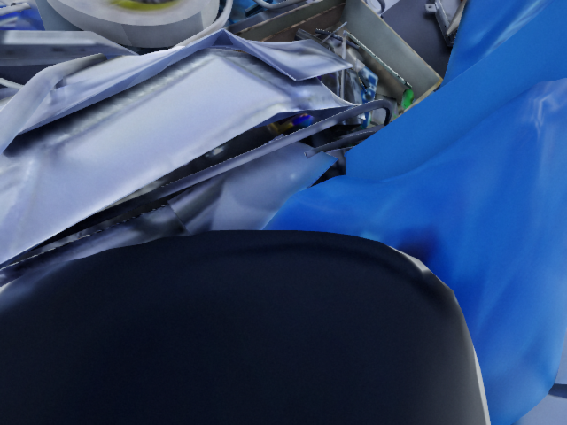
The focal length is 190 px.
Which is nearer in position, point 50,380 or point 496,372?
point 50,380

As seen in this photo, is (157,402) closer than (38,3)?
Yes

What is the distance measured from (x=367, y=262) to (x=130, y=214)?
122mm

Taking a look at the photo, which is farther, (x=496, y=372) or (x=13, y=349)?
(x=496, y=372)

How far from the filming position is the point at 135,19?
0.12 m

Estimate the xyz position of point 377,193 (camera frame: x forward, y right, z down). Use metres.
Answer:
(0.074, 0.036, -0.007)

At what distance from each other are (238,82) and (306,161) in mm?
39

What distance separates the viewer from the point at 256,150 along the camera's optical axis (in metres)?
0.07

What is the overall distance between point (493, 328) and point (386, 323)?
0.07 metres

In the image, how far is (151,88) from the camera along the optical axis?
6.6 centimetres

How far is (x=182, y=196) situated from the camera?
0.253 ft

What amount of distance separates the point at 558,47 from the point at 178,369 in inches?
4.83

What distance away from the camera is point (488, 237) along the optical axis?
0.197ft

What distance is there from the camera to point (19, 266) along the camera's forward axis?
0.07 m

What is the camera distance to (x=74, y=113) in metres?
0.06

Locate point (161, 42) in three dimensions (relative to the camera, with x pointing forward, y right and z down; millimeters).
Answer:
(134, -84, -117)

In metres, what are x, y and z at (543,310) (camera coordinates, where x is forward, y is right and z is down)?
(0.075, 0.101, 0.038)

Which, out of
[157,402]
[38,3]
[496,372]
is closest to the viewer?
[157,402]

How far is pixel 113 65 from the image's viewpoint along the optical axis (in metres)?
0.07

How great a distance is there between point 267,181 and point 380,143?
0.05 meters

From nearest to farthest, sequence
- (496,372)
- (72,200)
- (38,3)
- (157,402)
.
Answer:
(157,402) → (72,200) → (496,372) → (38,3)

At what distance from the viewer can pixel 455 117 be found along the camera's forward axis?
0.215ft

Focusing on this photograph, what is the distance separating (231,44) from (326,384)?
106mm
